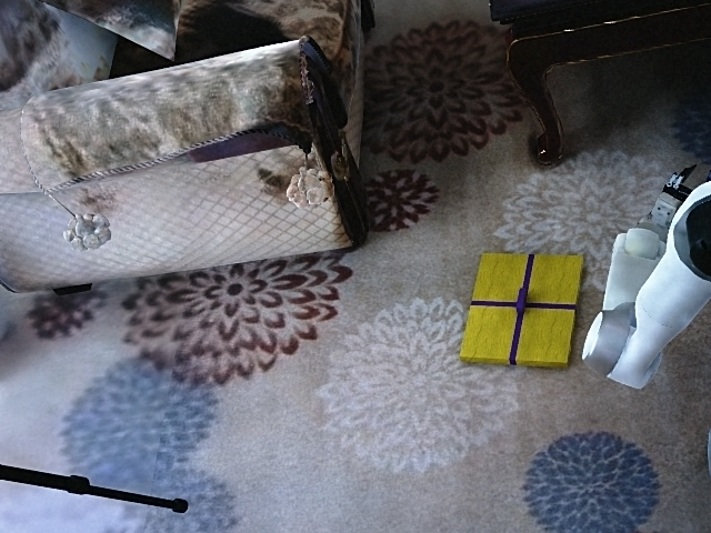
The picture puts the lid at (526, 290) at a depth of 2.36 meters.
The picture puts pixel (687, 376) at a depth of 2.16 meters.
The picture puts pixel (677, 18) at a depth of 2.30 meters.
The picture puts pixel (106, 365) at a depth of 2.60 meters.
The picture puts pixel (79, 162) at a depth of 2.18 meters.
The picture puts pixel (204, 31) at a depth of 2.59 meters.
